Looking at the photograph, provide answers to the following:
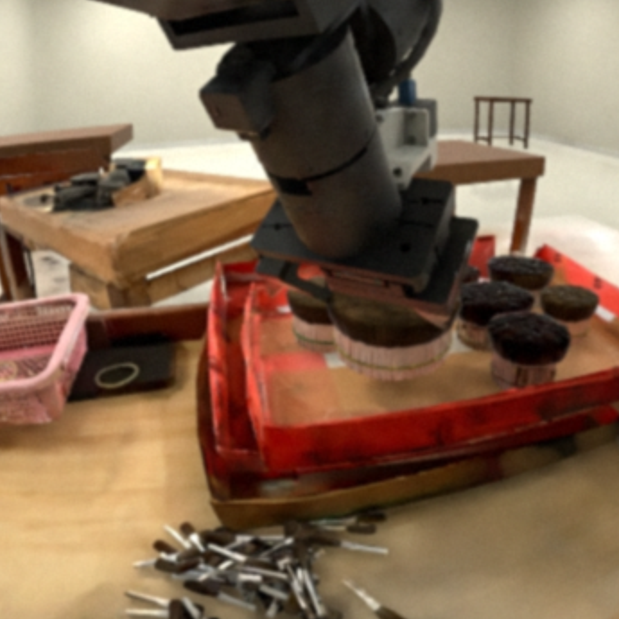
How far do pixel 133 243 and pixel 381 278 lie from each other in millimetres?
653

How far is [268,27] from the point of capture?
0.489 feet

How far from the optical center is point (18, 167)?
1558 millimetres

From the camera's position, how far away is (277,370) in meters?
0.39

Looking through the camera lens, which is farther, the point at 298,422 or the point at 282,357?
the point at 282,357

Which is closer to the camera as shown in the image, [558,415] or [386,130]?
[386,130]

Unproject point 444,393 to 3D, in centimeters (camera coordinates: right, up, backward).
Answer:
(9.4, -6.2, -34.4)

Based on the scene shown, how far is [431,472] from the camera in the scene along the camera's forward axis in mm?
301

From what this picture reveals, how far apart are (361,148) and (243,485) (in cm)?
25.3

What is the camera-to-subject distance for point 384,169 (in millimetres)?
219

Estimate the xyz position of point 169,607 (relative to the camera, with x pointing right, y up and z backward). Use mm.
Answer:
(-83, -167, -241)

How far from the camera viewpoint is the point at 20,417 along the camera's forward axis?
37.2 centimetres

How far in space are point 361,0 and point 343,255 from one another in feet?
0.40

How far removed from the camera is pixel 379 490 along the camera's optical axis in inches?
11.77

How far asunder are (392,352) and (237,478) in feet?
0.48

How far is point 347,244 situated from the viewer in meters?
0.24

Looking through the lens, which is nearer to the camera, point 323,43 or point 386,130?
point 323,43
